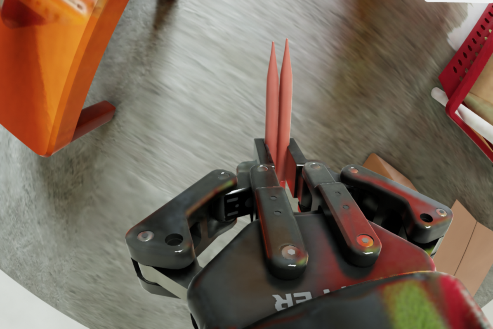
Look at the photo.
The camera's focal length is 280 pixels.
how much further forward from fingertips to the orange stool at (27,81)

186 millimetres

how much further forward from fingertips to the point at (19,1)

181 millimetres

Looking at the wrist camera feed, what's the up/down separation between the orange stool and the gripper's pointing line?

up by 29 millimetres

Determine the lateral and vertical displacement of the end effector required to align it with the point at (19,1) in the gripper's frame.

left by 325 millimetres and up by 149 millimetres

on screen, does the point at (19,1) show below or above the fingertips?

above

